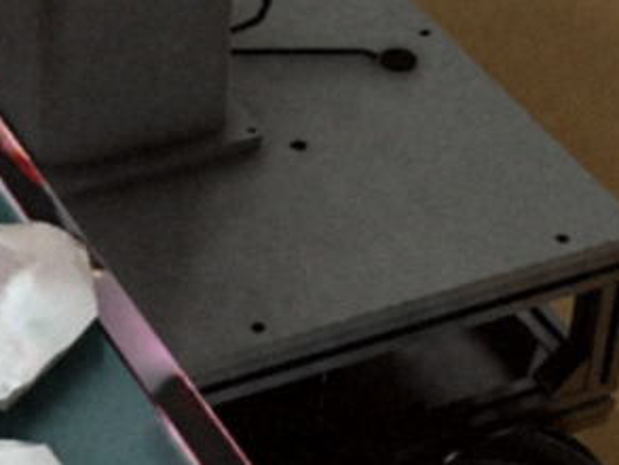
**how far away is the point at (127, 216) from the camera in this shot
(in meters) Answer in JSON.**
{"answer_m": 1.54}

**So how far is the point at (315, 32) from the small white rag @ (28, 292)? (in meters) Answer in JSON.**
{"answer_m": 0.96}

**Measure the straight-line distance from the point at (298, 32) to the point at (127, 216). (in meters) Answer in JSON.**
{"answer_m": 0.27}

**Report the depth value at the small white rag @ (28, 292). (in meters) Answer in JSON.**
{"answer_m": 0.80}

